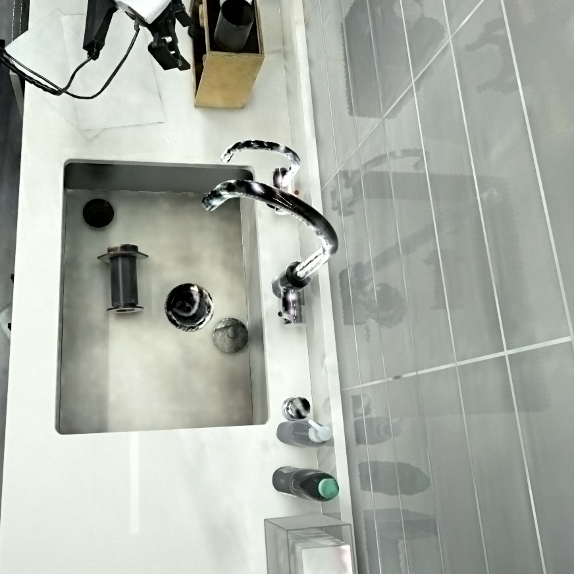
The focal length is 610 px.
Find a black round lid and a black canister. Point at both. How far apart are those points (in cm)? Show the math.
Black round lid: pixel (93, 214), depth ≈ 142.2 cm
Black canister: pixel (234, 35), depth ≈ 115.2 cm
Difference across the image ≈ 46.0 cm
Depth difference = 142.2 − 115.2 = 27.0 cm
Straight-line distance = √(difference across the image² + depth difference²) = √(46.0² + 27.0²) = 53.3 cm
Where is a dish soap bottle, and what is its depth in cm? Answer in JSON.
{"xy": [317, 482], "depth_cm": 98.9}
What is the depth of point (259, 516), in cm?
114.7
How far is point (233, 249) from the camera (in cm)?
147.2
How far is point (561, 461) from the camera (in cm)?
58.6
